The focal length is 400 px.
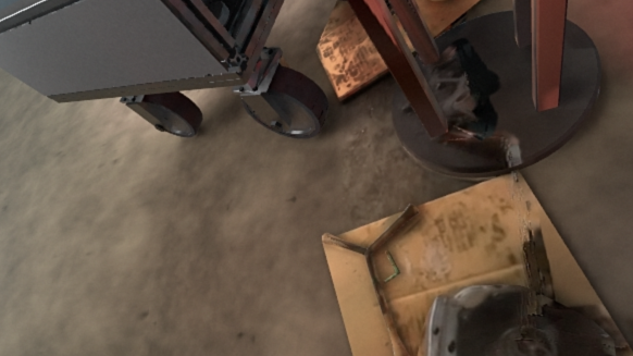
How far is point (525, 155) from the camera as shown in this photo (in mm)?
512

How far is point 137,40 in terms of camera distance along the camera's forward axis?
1.592 feet

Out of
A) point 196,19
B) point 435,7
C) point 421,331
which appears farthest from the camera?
point 435,7

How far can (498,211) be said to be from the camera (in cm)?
50.2

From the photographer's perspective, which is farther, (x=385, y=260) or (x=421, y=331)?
(x=385, y=260)

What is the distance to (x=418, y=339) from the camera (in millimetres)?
469

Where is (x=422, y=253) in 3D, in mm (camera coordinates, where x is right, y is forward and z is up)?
(141, 523, -101)

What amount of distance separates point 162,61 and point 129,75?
0.096 meters

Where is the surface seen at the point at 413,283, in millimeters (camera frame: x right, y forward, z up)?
(127, 507, -138)

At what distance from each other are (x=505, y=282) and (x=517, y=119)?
8.67 inches

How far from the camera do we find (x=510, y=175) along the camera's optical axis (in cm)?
51.9

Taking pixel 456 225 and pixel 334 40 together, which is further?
pixel 334 40

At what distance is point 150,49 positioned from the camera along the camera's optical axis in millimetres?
493

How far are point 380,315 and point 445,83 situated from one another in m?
0.362

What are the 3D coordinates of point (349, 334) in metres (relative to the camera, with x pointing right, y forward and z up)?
(0.045, 0.513, -0.211)

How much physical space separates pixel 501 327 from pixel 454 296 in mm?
71

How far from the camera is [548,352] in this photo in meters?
0.363

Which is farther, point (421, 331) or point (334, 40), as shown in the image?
point (334, 40)

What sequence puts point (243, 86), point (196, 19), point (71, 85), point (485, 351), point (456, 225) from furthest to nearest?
point (71, 85) > point (243, 86) > point (456, 225) > point (196, 19) > point (485, 351)

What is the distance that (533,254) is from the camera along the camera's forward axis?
0.457m

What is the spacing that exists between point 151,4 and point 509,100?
454 mm

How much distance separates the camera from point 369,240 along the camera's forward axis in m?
0.572

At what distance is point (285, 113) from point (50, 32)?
33.1cm
